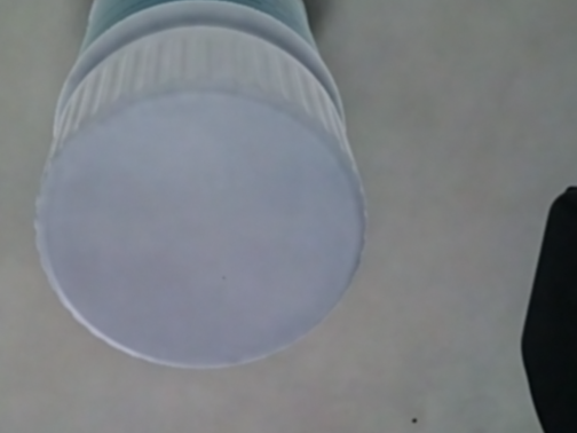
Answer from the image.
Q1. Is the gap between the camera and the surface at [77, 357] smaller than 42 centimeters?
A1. Yep.

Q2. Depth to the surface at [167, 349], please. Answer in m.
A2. Around 0.104 meters.

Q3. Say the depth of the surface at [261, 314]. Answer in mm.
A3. It's about 102 millimeters away.

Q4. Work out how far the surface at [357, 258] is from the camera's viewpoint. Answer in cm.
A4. Its depth is about 10.0 centimeters.

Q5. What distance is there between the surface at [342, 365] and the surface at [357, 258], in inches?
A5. It comes to 4.0 inches.

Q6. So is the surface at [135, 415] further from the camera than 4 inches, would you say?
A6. Yep.

